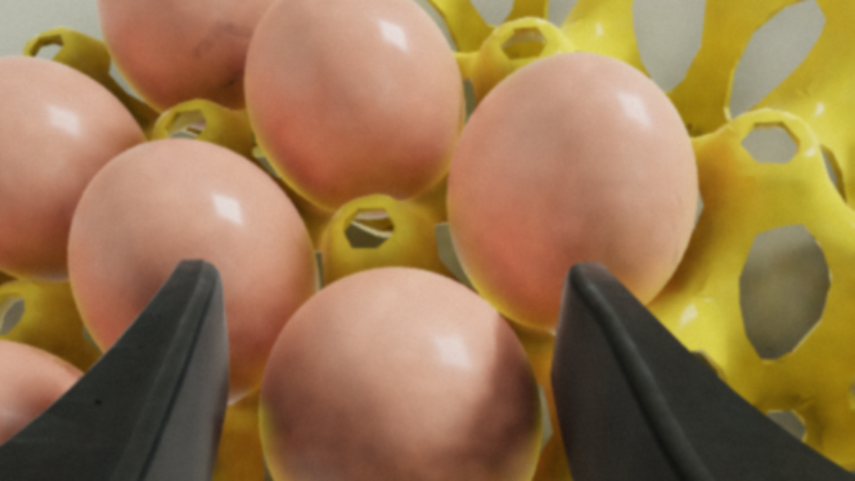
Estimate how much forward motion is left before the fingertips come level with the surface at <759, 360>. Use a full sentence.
The forward offset of the surface at <759, 360> from the gripper's fingertips along the gripper's pointing direction is 2 centimetres.
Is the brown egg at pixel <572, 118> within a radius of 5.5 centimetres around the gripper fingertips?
Yep
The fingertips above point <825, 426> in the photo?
Yep.
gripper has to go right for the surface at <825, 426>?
Yep
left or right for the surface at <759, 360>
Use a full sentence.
Relative to my fingers, the surface at <759, 360> is on my right.
